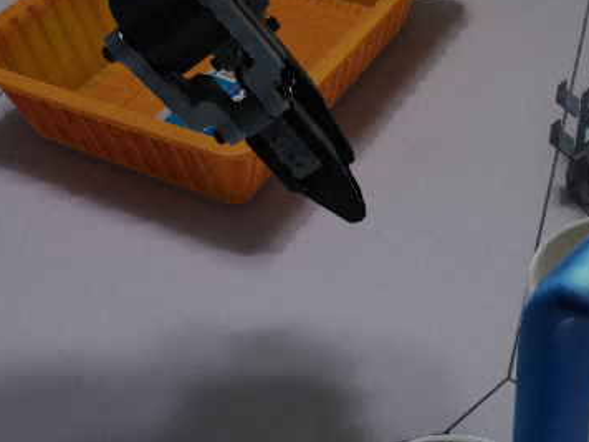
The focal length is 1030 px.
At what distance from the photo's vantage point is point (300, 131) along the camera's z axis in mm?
343

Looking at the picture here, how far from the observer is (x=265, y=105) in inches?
12.70

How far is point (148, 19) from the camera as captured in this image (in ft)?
0.969

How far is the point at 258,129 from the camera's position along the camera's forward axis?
0.329 m

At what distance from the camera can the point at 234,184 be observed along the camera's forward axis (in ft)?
1.777

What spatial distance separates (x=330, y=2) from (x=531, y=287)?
357 mm

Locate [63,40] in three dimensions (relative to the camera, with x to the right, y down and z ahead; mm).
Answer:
(-140, -110, 628)

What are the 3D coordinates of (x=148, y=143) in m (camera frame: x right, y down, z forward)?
(-0.078, -0.042, 0.550)

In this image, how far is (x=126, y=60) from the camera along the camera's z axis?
30.5 centimetres

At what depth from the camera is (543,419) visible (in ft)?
0.602

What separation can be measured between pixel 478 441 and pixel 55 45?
381 millimetres

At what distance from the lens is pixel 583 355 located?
0.182m

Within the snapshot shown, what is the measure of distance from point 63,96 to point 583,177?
279mm

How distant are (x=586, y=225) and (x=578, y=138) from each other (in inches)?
4.69

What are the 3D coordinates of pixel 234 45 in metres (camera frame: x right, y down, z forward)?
(-0.022, -0.064, 0.374)

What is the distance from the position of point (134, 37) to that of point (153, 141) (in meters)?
0.247

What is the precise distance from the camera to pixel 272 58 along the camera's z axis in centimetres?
31.4
